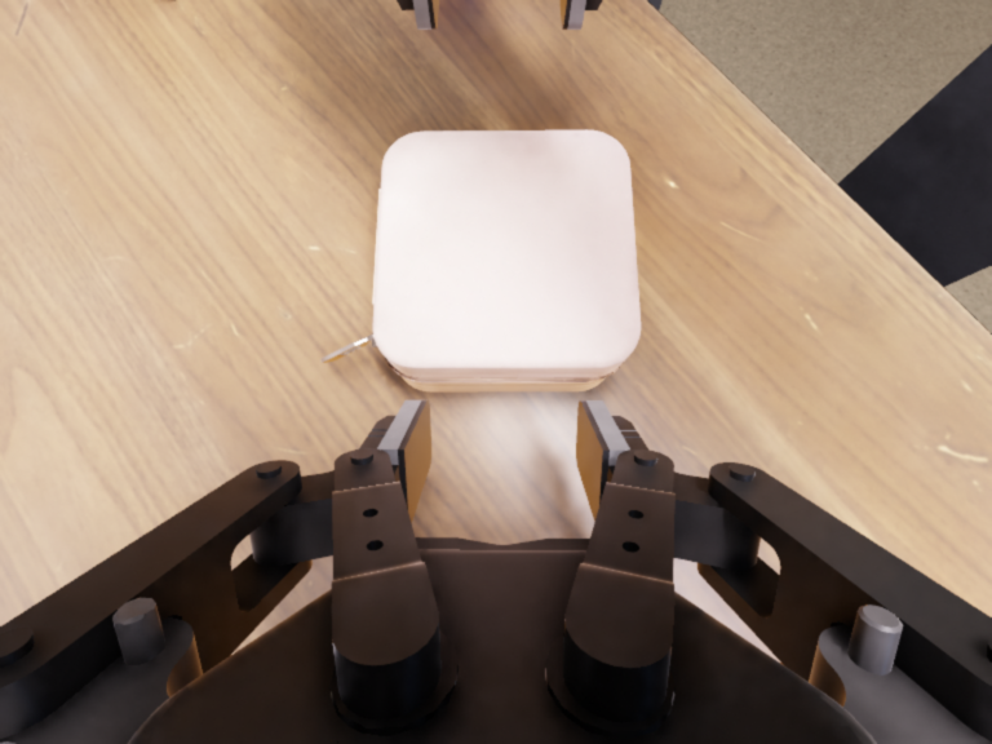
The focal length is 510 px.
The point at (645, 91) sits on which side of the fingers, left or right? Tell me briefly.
The point at (645, 91) lies to the gripper's right.
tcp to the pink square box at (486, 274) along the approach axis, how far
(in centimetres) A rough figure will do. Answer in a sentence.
Only counting the approach direction, the pink square box at (486, 274) is forward of the fingertip plane by 5 cm.
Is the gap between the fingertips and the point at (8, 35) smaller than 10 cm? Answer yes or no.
No
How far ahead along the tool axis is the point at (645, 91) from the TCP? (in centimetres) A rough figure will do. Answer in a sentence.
Only counting the approach direction, the point at (645, 91) is forward of the fingertip plane by 15 cm.
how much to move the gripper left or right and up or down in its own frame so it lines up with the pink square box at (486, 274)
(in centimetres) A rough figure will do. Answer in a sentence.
It's 1 cm left and 4 cm up in the gripper's frame.
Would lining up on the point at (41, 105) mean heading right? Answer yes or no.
No
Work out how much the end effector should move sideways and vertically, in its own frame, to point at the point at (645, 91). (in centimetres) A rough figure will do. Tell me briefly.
It's 7 cm right and 13 cm up.
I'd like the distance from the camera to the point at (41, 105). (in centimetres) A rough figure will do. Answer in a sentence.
The point at (41, 105) appears at a camera distance of 26 cm.
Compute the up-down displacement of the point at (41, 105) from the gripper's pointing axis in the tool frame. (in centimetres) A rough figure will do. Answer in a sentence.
In the wrist camera image, the vertical offset of the point at (41, 105) from the gripper's pointing line is 12 cm up.
